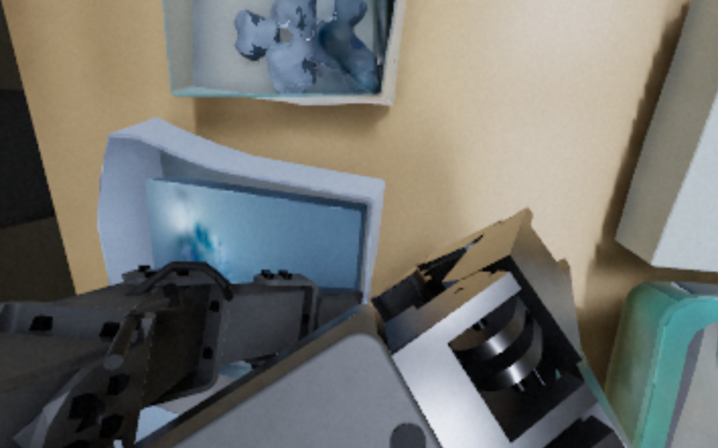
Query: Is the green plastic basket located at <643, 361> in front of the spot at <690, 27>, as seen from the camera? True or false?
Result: false
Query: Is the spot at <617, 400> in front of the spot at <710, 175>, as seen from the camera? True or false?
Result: false
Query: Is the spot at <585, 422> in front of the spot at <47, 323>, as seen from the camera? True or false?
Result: true
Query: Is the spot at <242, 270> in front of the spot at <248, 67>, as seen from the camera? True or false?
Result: true
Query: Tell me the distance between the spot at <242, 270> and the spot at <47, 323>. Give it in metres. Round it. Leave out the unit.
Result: 0.09
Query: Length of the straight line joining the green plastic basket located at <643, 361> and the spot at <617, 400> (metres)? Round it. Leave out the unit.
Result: 0.04
